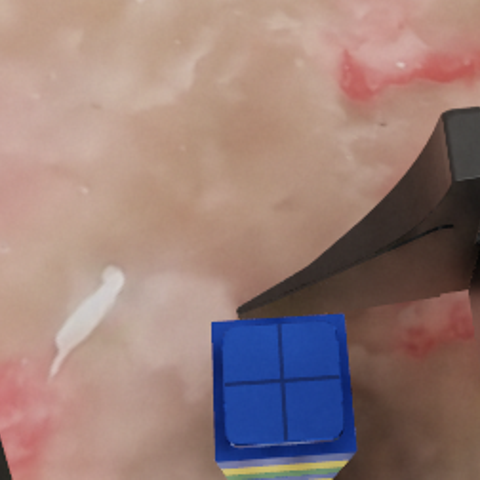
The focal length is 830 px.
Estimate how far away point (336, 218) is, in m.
0.332
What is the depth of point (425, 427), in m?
0.301
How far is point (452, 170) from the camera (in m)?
0.200
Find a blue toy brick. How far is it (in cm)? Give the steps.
Location: (256, 410)
Edges: (277, 318), (286, 464)
Size in the image = √((286 - 277)² + (464 - 318)²) = 146 px
True size ≈ 3.3 cm
Depth = focal length · true size / size in the image = 830 · 3.3 / 146 = 18.8 cm
